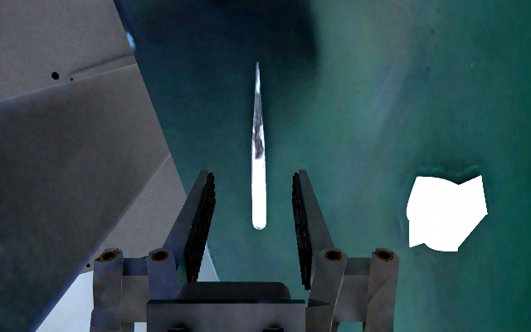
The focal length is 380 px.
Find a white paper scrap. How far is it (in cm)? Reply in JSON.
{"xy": [440, 211], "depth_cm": 29.9}
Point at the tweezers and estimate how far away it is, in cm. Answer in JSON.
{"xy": [258, 147], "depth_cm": 27.6}
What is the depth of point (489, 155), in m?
0.286
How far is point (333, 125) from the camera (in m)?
0.279
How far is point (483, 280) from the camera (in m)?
0.323
